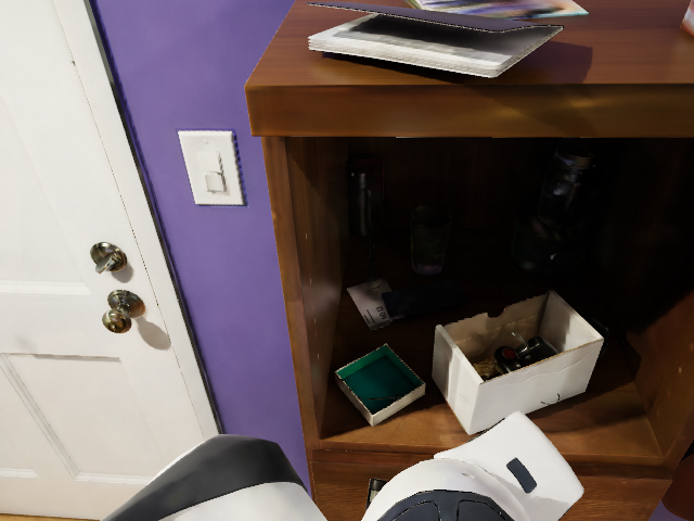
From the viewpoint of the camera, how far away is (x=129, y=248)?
94.9cm

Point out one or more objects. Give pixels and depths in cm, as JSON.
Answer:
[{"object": "white printed packet", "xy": [376, 317], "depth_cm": 69.2}, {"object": "drinking glass", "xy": [422, 226], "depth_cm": 69.8}, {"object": "dark jar", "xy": [575, 205], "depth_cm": 68.6}, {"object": "teal box", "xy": [388, 381], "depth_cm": 61.3}, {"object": "dark round container", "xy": [544, 257], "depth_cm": 71.9}, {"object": "booklet", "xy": [394, 42], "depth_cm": 31.4}]

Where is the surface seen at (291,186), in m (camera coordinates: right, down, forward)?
(-0.038, -0.051, 0.376)

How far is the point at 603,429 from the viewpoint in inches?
22.01

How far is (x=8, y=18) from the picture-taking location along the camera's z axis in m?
0.719

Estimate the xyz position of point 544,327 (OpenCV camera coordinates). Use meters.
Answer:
(0.224, 0.075, 0.625)

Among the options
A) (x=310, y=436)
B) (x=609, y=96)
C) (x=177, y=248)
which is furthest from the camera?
(x=177, y=248)

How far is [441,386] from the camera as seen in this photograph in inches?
23.36

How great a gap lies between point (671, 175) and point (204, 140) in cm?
58.8

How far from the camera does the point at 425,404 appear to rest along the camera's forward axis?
591 mm

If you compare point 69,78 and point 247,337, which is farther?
point 247,337

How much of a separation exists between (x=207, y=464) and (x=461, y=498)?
126mm

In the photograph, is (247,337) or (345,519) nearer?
(345,519)

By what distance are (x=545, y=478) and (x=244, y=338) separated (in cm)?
78.7

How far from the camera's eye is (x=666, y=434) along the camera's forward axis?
529 mm

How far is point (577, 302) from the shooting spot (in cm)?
70.3

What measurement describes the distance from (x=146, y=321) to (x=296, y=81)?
2.819 ft

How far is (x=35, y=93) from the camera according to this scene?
782mm
